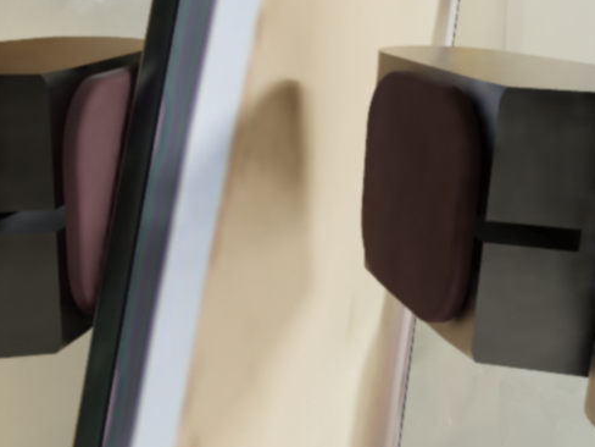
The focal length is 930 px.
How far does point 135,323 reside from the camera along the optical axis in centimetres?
11.3

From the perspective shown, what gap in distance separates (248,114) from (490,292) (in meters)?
0.05

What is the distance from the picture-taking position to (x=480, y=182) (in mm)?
108

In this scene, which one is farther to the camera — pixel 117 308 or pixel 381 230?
pixel 381 230

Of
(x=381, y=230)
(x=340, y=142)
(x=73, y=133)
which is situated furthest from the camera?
(x=340, y=142)

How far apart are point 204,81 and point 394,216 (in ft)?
0.10

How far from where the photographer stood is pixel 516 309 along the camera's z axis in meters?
0.11

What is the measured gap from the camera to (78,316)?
0.373 ft

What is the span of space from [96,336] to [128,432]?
0.51 inches

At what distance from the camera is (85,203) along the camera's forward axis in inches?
4.23

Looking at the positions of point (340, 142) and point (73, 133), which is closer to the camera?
point (73, 133)

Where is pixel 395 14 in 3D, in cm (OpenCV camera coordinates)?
(2.0, -4.3, 19.5)

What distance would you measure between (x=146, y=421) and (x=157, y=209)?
0.03m

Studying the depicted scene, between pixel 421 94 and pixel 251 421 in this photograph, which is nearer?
pixel 421 94

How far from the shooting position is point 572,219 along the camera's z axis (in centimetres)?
10.5

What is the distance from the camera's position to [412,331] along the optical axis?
218 mm

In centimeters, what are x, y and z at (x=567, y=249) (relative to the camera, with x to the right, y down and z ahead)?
(3.1, 0.3, 10.7)

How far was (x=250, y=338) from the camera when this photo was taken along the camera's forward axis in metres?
0.14

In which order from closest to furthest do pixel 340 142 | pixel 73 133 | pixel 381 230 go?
pixel 73 133 → pixel 381 230 → pixel 340 142

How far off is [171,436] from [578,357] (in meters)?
0.05

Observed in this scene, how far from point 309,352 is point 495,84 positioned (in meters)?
0.07

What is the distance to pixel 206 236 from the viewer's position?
12.8cm

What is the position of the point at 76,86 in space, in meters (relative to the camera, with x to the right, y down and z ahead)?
(-0.026, -0.016, 0.108)
